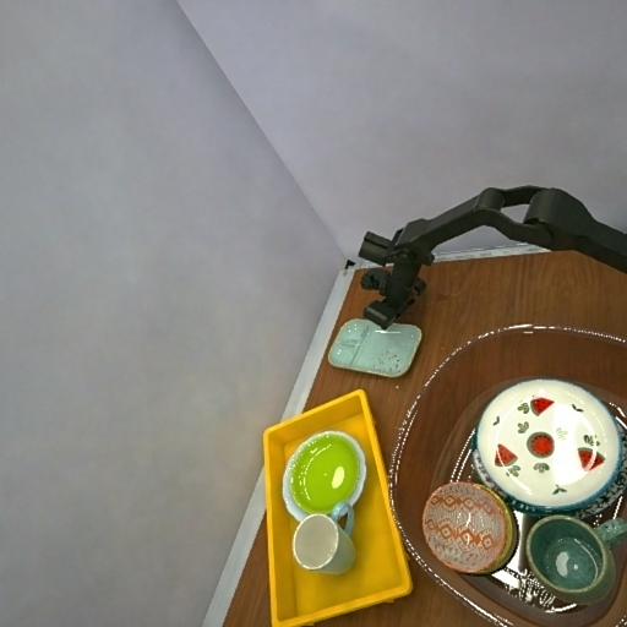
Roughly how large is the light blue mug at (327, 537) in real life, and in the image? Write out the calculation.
Physical size ≈ 10.0 cm
Opposite edges: (293, 537), (351, 537)
Size in the image = 351 - 293 = 58 px
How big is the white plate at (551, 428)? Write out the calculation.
Physical size ≈ 20.1 cm
Opposite edges: (549, 379), (549, 509)
Size in the image = 509 - 379 = 130 px
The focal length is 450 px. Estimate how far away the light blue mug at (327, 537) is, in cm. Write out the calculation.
Distance = focal length · physical size / size in the image = 450 · 10.0 / 58 = 77.6 cm
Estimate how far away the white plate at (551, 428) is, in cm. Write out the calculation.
Distance = focal length · physical size / size in the image = 450 · 20.1 / 130 = 69.6 cm
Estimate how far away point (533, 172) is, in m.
0.911
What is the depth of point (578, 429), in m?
0.691
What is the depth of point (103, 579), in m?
0.716
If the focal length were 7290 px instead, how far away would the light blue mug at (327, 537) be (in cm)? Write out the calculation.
Distance = focal length · physical size / size in the image = 7290 · 10.0 / 58 = 1256.9 cm
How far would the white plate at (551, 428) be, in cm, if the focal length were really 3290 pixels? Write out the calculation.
Distance = focal length · physical size / size in the image = 3290 · 20.1 / 130 = 508.7 cm
